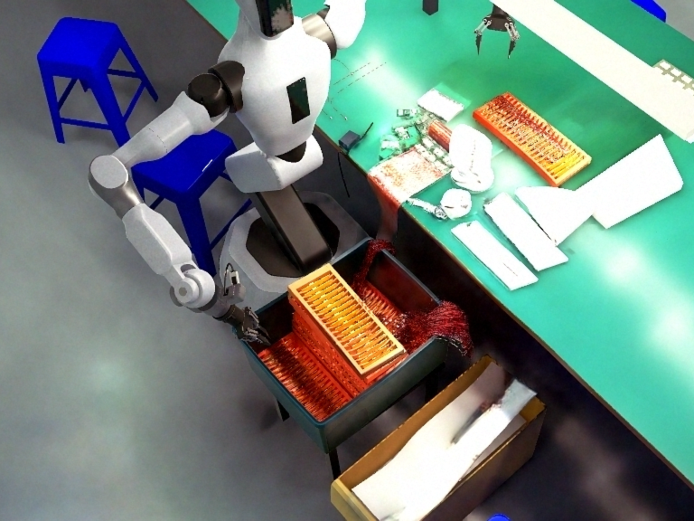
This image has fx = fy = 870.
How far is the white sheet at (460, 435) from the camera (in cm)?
263.2
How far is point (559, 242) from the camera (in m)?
2.48
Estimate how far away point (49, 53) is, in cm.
356.9
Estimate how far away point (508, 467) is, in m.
2.79
